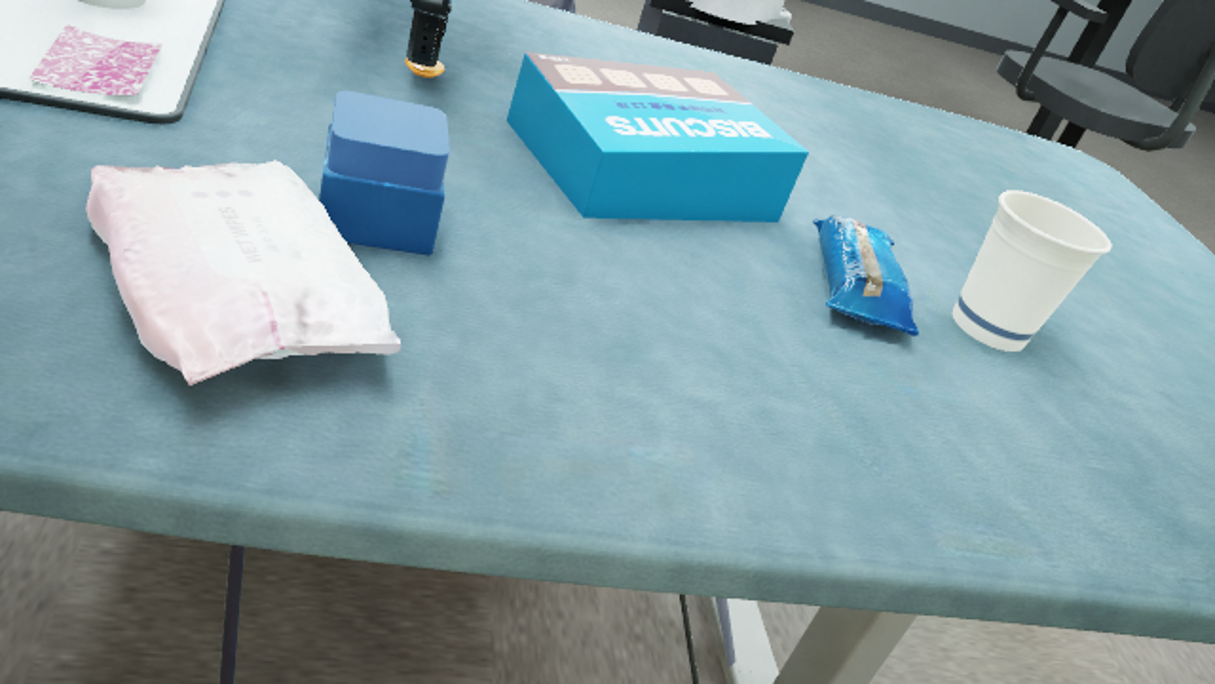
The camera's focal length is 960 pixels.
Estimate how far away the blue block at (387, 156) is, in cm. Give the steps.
True size ≈ 8.2 cm
Opposite edges: (373, 246), (396, 100)
Size in pixels = √((396 − 373)² + (246 − 100)²) = 148 px
Distance from the camera = focal length × true size ÷ size in pixels = 960 × 8.2 ÷ 148 = 53.2 cm
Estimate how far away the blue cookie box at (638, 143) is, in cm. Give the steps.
True size ≈ 20.4 cm
Opposite edges: (514, 130), (804, 162)
Size in pixels = √((804 − 514)² + (162 − 130)²) = 292 px
Distance from the camera = focal length × true size ÷ size in pixels = 960 × 20.4 ÷ 292 = 67.1 cm
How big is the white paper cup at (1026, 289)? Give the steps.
True size ≈ 10.3 cm
Opposite edges: (1003, 349), (1061, 205)
Size in pixels = √((1061 − 1003)² + (349 − 205)²) = 155 px
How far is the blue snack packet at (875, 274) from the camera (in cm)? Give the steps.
True size ≈ 4.9 cm
Opposite edges: (828, 283), (903, 270)
Size in pixels = √((903 − 828)² + (283 − 270)²) = 76 px
Distance from the camera = focal length × true size ÷ size in pixels = 960 × 4.9 ÷ 76 = 61.9 cm
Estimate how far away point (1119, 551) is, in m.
0.483
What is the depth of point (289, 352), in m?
0.406
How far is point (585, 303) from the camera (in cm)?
53.0
